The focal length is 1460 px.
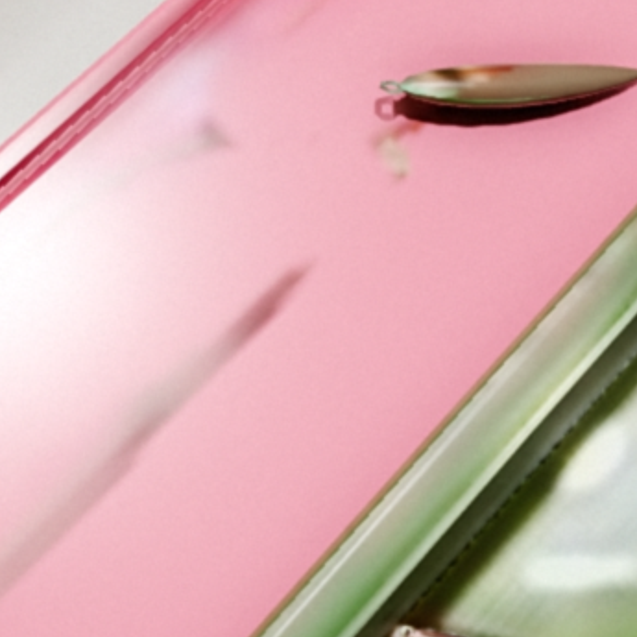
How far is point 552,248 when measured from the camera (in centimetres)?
22.7

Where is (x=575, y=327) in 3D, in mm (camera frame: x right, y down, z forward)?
(29, 1, 167)

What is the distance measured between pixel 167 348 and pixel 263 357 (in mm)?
14

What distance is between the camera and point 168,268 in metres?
0.21

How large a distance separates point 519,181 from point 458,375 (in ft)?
0.11

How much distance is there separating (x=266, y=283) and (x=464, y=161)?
0.121 ft

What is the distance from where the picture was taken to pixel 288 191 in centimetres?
22.1

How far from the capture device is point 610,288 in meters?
0.17

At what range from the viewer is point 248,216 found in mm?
219

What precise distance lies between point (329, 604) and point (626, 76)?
11.3 centimetres

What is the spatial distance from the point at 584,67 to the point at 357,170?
3.9cm

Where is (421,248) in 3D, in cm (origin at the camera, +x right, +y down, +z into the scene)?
(1.6, -1.1, 22.3)

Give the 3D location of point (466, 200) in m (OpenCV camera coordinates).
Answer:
(0.022, -0.018, 0.226)

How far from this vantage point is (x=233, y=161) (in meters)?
0.22

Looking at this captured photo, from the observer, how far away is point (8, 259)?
0.21m

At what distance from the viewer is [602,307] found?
168mm

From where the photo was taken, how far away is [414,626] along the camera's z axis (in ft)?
0.68
